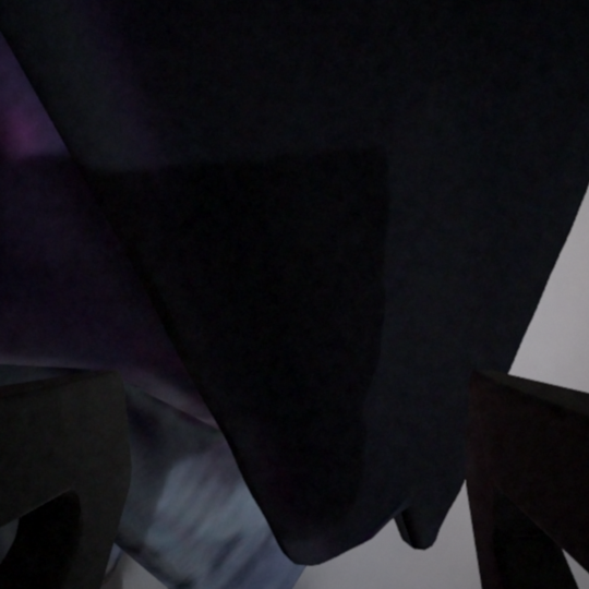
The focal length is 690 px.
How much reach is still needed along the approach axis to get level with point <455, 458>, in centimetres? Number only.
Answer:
7.5
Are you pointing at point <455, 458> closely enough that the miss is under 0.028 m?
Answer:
No
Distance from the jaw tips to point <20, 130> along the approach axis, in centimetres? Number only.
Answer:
1.1
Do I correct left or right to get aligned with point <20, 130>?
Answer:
left
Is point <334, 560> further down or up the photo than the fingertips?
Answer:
Down
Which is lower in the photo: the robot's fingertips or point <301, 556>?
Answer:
Point <301, 556>
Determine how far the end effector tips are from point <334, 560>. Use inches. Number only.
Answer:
7.2
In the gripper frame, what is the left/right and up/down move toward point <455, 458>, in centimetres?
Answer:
3.1 right, 5.3 down
